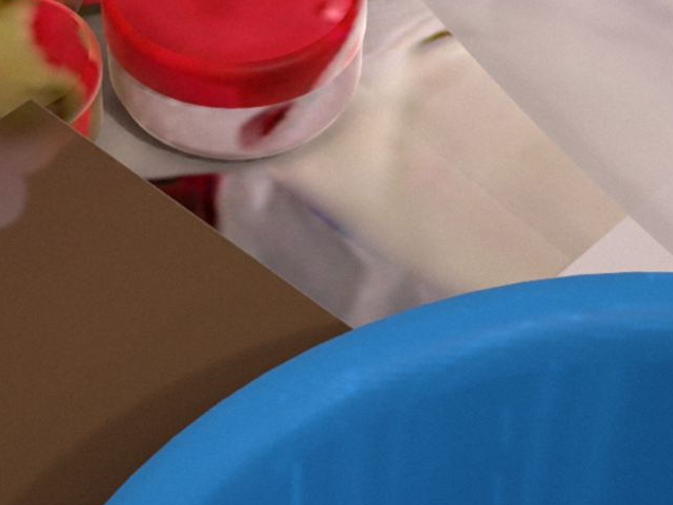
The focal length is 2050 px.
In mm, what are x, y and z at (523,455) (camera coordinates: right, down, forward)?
(38, 41, 414)

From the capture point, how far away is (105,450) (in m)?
0.420

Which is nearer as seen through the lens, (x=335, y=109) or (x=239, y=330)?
(x=239, y=330)

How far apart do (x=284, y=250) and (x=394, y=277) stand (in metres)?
0.029

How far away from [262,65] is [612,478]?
0.143 meters

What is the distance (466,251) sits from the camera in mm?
513

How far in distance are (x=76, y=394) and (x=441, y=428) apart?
0.266 feet

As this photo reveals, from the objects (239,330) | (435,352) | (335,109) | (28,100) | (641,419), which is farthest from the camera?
(335,109)

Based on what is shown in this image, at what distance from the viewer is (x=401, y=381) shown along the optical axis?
0.381m

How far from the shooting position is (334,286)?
1.655 ft

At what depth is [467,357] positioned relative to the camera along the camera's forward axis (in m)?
0.384

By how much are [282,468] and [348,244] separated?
0.145 metres

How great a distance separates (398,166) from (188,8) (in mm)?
68

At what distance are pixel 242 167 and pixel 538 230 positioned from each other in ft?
0.255

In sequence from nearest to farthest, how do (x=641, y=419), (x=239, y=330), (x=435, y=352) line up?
(x=435, y=352)
(x=641, y=419)
(x=239, y=330)

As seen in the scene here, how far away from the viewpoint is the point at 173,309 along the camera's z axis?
44.5 cm

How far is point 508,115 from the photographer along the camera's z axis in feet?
1.791

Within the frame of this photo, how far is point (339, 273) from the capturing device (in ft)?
1.664

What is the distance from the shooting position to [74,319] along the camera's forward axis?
0.443 meters

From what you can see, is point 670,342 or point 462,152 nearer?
point 670,342

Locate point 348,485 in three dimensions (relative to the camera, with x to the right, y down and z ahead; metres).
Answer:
(0.002, 0.045, 0.396)

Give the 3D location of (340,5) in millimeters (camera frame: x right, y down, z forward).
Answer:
(1, -62, 517)

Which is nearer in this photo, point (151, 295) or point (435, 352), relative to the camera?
point (435, 352)
